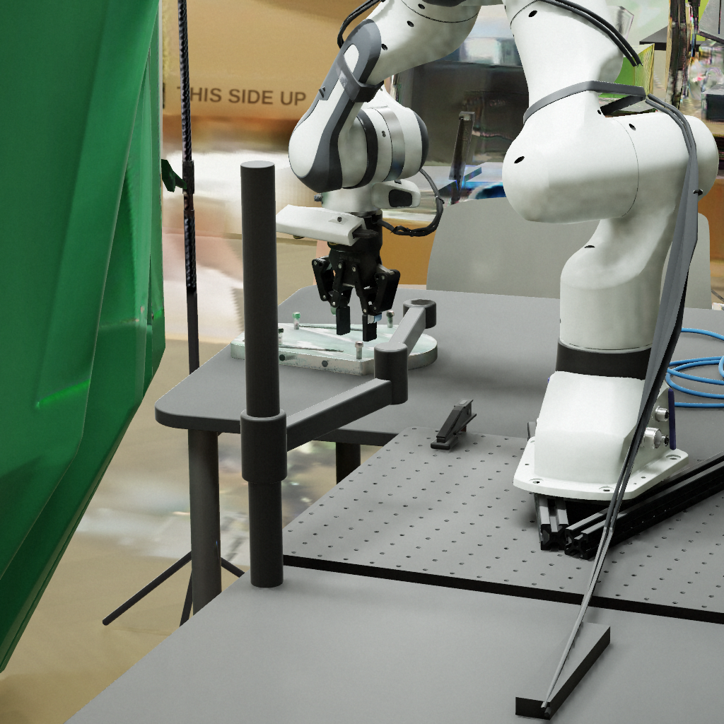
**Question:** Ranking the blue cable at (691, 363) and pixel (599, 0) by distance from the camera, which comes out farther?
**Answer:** the blue cable at (691, 363)

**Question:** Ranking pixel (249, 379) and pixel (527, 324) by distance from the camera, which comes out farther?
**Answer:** pixel (527, 324)

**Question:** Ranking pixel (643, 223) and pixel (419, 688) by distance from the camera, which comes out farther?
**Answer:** pixel (643, 223)

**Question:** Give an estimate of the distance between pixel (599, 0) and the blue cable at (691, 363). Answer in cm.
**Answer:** 77 cm

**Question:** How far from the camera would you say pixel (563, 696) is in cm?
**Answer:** 237 cm

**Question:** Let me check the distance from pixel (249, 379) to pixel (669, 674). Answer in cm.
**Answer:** 53 cm

